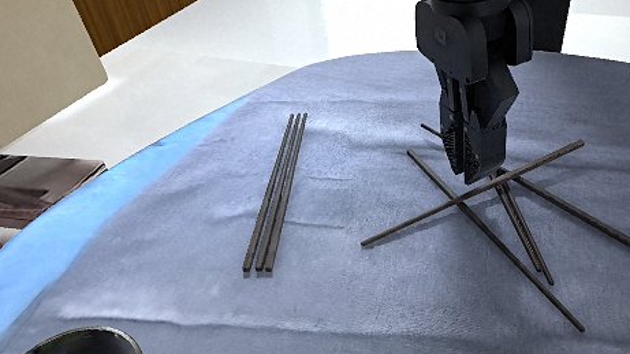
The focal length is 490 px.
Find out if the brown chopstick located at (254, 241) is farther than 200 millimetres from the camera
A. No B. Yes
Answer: B. Yes
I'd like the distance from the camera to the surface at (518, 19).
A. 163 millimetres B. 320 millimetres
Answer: B. 320 millimetres
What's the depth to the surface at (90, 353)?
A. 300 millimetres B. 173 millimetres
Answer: A. 300 millimetres
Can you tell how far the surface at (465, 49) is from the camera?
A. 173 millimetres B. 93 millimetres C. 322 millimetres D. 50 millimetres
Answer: C. 322 millimetres
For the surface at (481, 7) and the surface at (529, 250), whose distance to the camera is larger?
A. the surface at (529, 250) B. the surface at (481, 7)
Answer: A. the surface at (529, 250)
